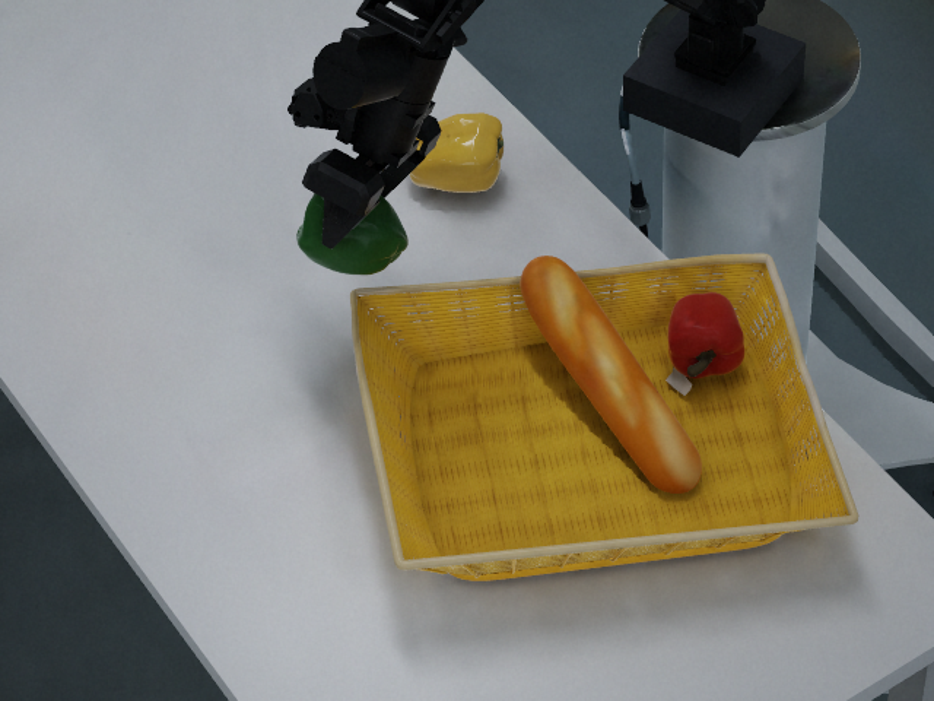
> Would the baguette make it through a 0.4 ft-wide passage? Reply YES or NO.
YES
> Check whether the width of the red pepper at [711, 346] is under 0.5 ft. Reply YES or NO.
YES
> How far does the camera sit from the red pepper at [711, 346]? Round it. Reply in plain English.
Somewhere near 8 ft.
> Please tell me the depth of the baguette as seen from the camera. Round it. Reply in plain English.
I'd say 8 ft.
